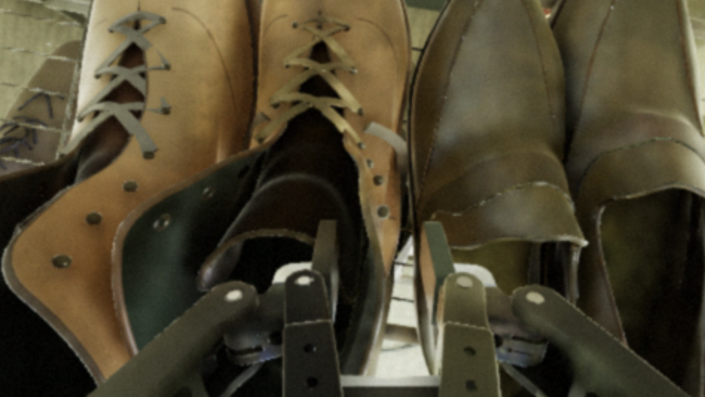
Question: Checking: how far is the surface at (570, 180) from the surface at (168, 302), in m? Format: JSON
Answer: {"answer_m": 0.23}

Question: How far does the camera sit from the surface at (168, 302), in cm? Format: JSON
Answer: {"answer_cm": 15}

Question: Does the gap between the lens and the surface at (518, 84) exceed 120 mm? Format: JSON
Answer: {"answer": true}

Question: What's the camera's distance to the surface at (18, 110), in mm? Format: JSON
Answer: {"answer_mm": 445}

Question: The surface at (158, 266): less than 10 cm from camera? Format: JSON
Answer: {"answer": false}

